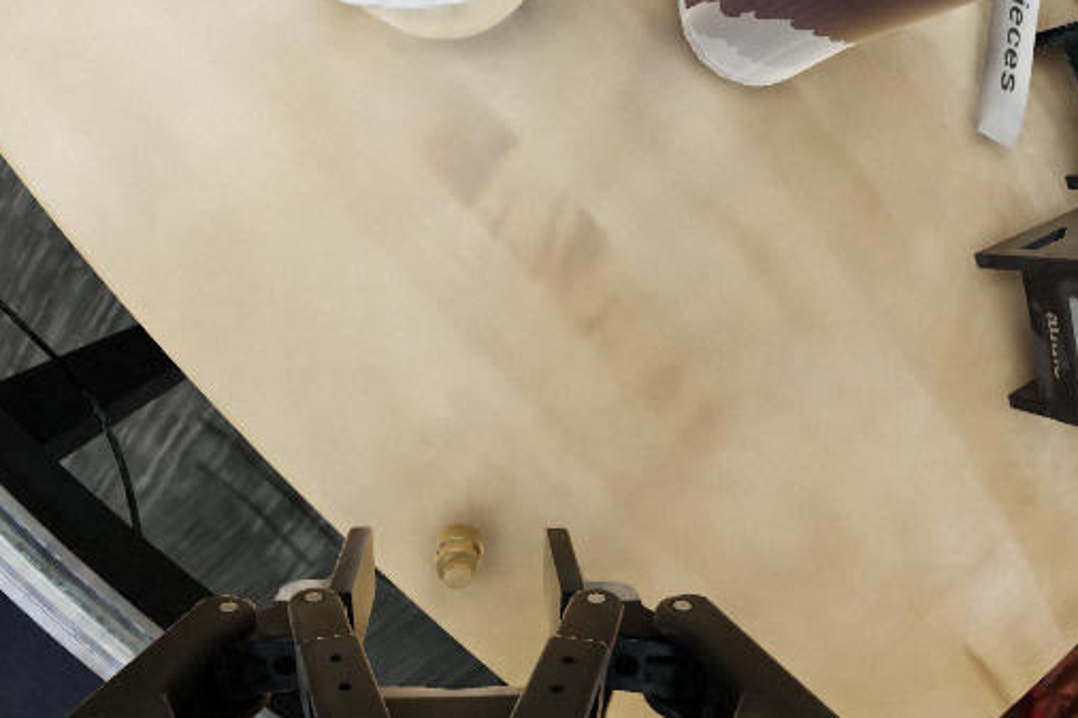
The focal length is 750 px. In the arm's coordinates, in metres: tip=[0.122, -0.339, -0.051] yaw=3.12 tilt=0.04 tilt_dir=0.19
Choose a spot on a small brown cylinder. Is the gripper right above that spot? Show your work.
Small brown cylinder: pixel (461, 565)
Where the gripper would land: (465, 501)
Offset right in the picture ≈ 0.000 m
Offset up in the picture ≈ -0.011 m
Picture right, in the arm's axes = (cos(yaw), sin(yaw)) = (cos(3.12), sin(3.12)) = (-1.000, 0.022)
Picture up, in the arm's axes = (-sin(yaw), cos(yaw)) = (-0.022, -1.000)
Move = offset right × picture right + offset up × picture up = 0.000 × (-1.000, 0.022) + (-0.011) × (-0.022, -1.000) = (0.000, 0.011) m
New position = tip + move = (0.122, -0.339) + (0.000, 0.011) = (0.122, -0.328) m
Length of the move = √(0.000² + 0.011²) = 0.011 m
Lined up (within 0.02 m)? 0.011 < 0.02, so yes
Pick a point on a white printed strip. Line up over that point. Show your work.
White printed strip: pixel (1006, 109)
Where the gripper would land: (465, 501)
Offset right in the picture ≈ 0.180 m
Offset up in the picture ≈ 0.135 m
Picture right, in the arm's axes = (cos(yaw), sin(yaw)) = (cos(3.12), sin(3.12)) = (-1.000, 0.022)
Picture up, in the arm's axes = (-sin(yaw), cos(yaw)) = (-0.022, -1.000)
Move = offset right × picture right + offset up × picture up = 0.180 × (-1.000, 0.022) + 0.135 × (-0.022, -1.000) = (-0.183, -0.131) m
New position = tip + move = (0.122, -0.339) + (-0.183, -0.131) = (-0.061, -0.470) m
Length of the move = √((-0.183)² + (-0.131)²) = 0.225 m
Lined up before the move (within 0.02 m)? 0.225 ≥ 0.02, so no
